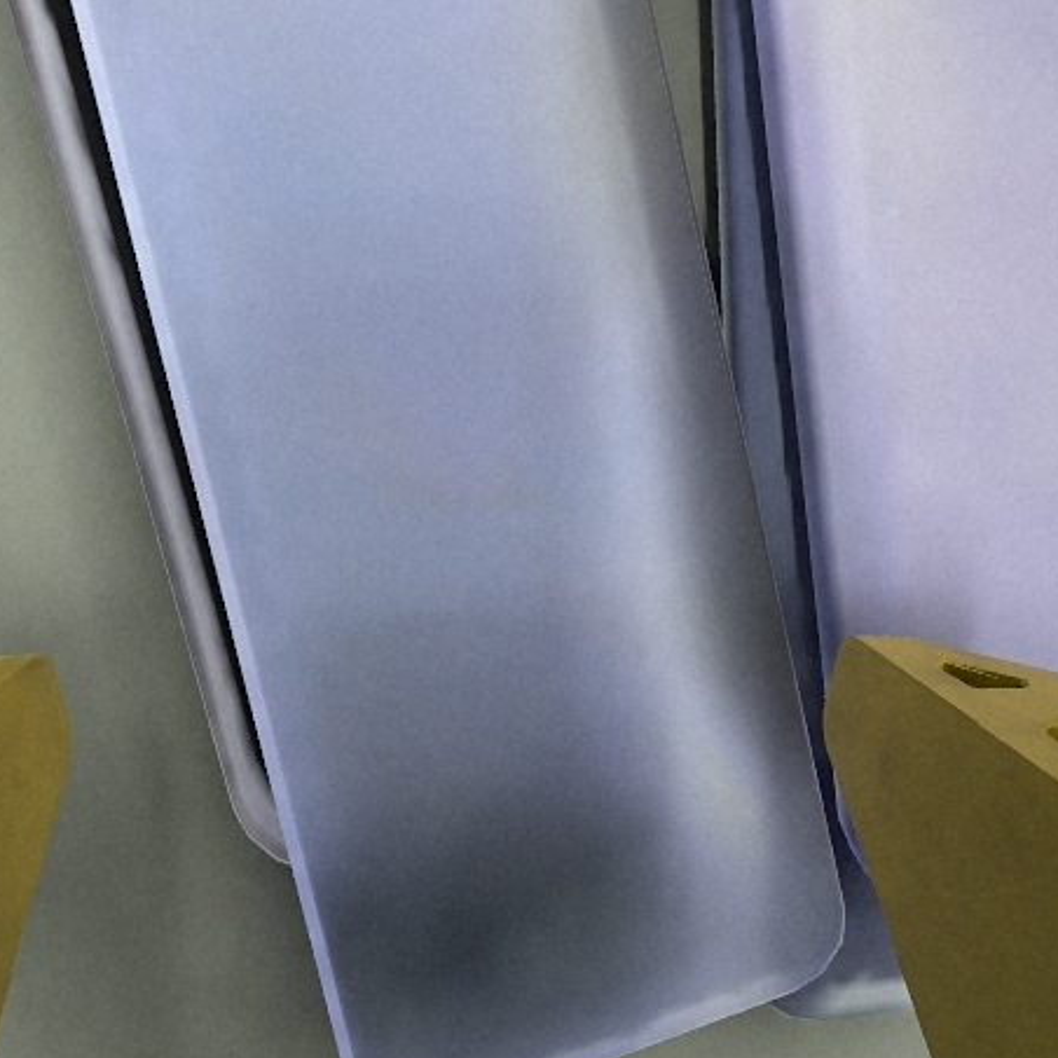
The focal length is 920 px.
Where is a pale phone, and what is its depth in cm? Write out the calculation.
Location: (399, 111)
Opposite edges: (192, 474), (722, 338)
Size in the image = √((722 - 192)² + (474 - 338)²) = 547 px
Actual size ≈ 6.4 cm
Distance = focal length × actual size / size in the image = 920 × 6.4 / 547 = 10.8 cm
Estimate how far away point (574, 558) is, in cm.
11.1
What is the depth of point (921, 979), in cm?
8.2
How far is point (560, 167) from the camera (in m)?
0.102
